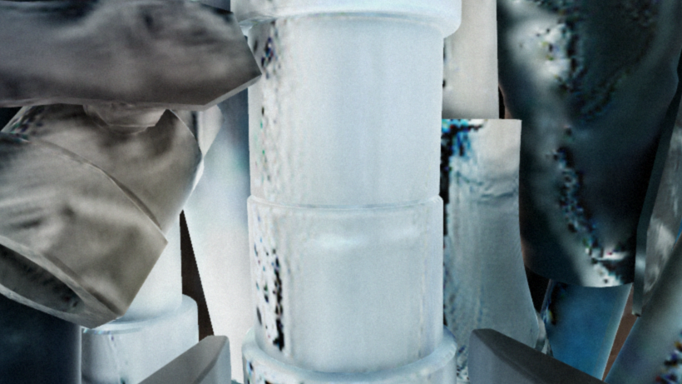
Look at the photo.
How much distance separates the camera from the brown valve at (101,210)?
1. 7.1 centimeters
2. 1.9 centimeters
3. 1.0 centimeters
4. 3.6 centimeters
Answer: 1. 7.1 centimeters
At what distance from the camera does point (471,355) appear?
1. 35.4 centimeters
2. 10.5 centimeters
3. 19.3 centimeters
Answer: 2. 10.5 centimeters
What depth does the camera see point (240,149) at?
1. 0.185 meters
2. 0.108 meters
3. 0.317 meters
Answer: 2. 0.108 meters
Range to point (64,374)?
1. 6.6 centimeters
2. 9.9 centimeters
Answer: 2. 9.9 centimeters
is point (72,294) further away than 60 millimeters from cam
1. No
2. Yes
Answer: 2. Yes
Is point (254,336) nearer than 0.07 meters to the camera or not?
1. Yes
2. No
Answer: 2. No
